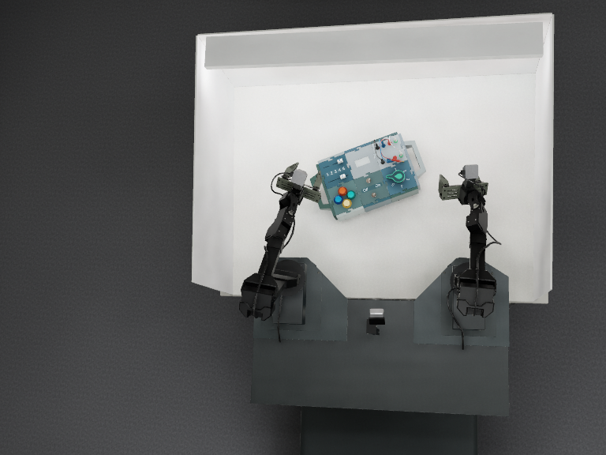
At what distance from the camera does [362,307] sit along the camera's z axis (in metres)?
2.439

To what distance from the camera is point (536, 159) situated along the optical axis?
8.081ft

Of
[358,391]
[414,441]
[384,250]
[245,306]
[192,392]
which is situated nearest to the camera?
[245,306]

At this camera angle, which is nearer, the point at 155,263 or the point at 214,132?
the point at 214,132

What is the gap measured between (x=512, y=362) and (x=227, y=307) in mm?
1304

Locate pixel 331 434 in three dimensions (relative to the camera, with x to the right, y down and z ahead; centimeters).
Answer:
(11.6, 85.5, 298.7)

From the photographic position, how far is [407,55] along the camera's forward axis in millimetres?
2192

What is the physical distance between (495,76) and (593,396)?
1.434 m

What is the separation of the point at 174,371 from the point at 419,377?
1.421 m

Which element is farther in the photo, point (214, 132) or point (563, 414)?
point (563, 414)

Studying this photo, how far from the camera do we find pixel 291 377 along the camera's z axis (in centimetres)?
244.1

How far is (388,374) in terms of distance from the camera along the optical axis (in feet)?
7.826

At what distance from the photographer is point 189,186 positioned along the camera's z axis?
138.76 inches

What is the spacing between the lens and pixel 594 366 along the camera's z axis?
305.6 cm

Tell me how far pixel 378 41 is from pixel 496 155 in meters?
0.641

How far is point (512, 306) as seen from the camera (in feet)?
10.360

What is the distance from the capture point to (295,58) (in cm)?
225.6

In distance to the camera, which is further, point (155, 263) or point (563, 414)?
point (155, 263)

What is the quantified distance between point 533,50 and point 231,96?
44.06 inches

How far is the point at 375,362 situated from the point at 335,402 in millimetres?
186

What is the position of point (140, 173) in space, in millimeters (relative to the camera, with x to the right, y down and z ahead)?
(-806, -269, 3583)

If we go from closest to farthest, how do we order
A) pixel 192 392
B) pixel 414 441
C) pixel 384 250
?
pixel 384 250
pixel 414 441
pixel 192 392

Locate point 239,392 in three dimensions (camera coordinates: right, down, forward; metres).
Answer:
(-0.291, 0.758, 3.306)
